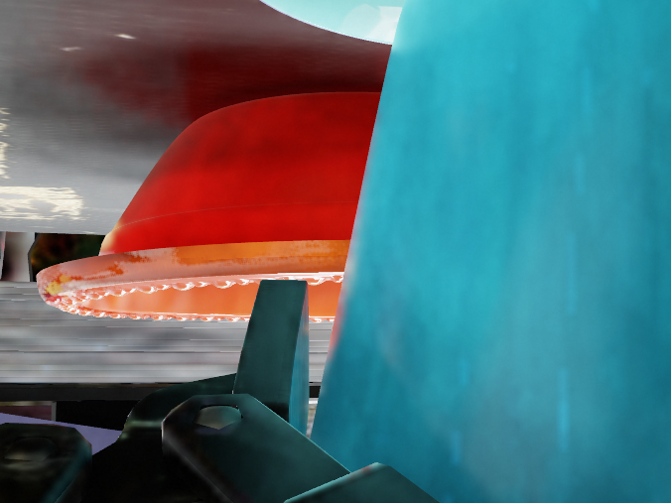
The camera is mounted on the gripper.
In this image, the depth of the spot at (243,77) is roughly 27.4 cm.
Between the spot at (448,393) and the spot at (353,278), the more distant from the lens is the spot at (353,278).
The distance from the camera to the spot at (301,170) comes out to 26.1 cm.
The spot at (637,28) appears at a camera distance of 13.0 cm.
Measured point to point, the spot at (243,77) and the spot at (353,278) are 13.6 cm apart.
